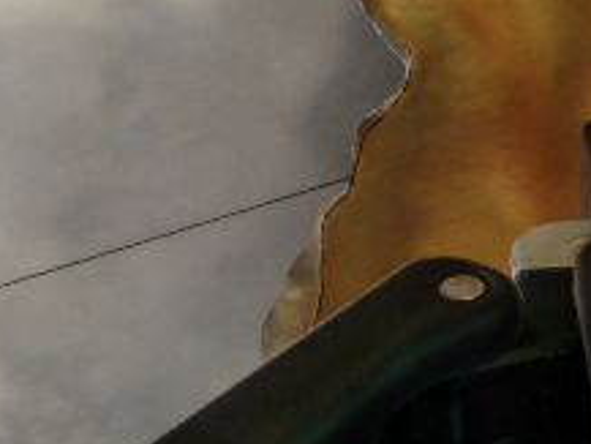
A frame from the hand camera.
**Question:** Tell me if the spot at pixel column 55, row 189 is farther away than the spot at pixel column 562, row 181.
A: No
B: Yes
**Answer:** B

**Question:** Length of the straight line joining the spot at pixel column 102, row 107 and the spot at pixel column 562, row 181?
A: 45 millimeters
B: 92 millimeters
**Answer:** B

**Question:** How far are the spot at pixel column 55, row 189 and the spot at pixel column 325, row 31 from each other?
A: 65 millimeters
B: 38 millimeters
**Answer:** A

**Question:** How far away from the viewer does the spot at pixel column 102, row 107 sit?
A: 120 millimeters
B: 492 millimeters
C: 242 millimeters
D: 997 millimeters
**Answer:** C

**Question:** For this image, determine the depth of the spot at pixel column 325, row 31.
A: 451 millimeters
B: 231 millimeters
C: 879 millimeters
**Answer:** B

**Question:** what is distance of the spot at pixel column 156, row 183 to the camera
A: 170 millimeters
B: 249 millimeters
C: 365 millimeters
D: 534 millimeters
**Answer:** B

**Question:** How far into the scene is the spot at pixel column 110, row 317, counting from the camera?
A: 264 millimeters
B: 655 millimeters
C: 168 millimeters
D: 416 millimeters
**Answer:** A

**Question:** From where this photo was taken, how far away is the spot at pixel column 104, row 50?
A: 122 millimeters
B: 237 millimeters
**Answer:** B

